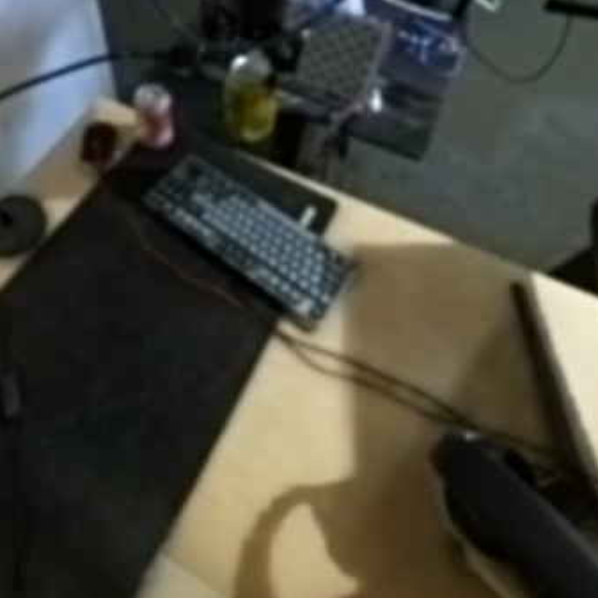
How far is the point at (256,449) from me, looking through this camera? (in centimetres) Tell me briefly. Maybe 68.4cm.
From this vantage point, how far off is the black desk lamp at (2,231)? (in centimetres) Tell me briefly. 67.9cm.
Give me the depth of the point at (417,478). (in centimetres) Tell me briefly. That's 71.3cm.
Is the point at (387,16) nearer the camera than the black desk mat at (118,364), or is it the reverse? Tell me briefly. The black desk mat at (118,364) is in front.
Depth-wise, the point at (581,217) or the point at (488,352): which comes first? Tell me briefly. That's the point at (488,352).
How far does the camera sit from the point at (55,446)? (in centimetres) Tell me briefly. 62.7cm or so.
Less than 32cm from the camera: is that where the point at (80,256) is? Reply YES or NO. NO.
